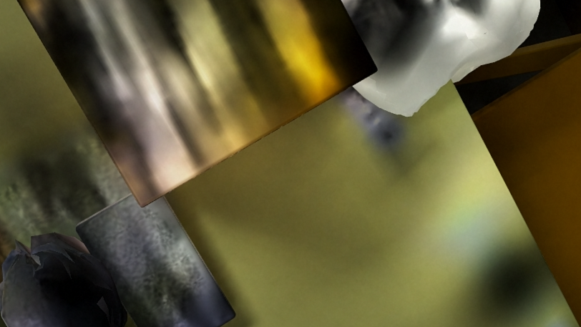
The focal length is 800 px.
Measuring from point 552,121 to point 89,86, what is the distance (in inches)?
28.17

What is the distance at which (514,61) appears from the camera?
1474 millimetres

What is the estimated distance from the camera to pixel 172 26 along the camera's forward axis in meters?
0.525

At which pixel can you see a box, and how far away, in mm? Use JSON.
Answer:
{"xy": [212, 33], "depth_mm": 531}

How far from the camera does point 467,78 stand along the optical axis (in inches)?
66.48

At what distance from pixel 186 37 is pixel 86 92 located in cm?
7.4

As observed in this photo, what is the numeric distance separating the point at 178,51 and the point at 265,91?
6.3 centimetres

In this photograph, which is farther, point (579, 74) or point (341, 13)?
point (579, 74)

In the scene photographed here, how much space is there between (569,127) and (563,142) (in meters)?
0.021

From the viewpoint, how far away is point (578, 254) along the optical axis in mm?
1064

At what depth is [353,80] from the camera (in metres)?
0.552

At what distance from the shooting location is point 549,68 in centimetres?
106.5

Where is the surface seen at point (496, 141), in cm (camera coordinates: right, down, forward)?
(26.8, -2.9, 103.4)

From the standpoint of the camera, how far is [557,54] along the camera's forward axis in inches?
52.52

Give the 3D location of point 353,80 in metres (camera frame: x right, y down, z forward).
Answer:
(0.044, -0.057, 0.553)

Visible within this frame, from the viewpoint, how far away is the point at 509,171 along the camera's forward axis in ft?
3.409

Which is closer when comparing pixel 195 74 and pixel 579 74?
pixel 195 74

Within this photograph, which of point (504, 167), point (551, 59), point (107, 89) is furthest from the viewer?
point (551, 59)
